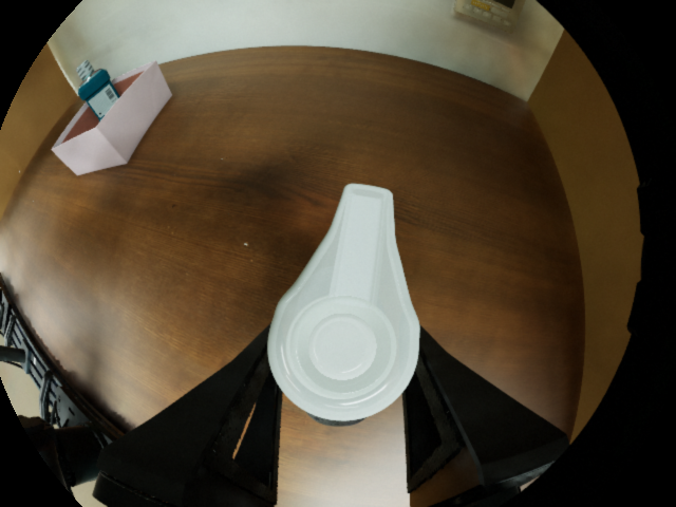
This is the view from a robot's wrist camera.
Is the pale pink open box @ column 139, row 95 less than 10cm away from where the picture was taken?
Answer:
nope
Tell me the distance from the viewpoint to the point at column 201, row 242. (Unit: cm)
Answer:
about 23.9cm
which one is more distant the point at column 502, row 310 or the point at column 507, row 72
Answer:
the point at column 507, row 72
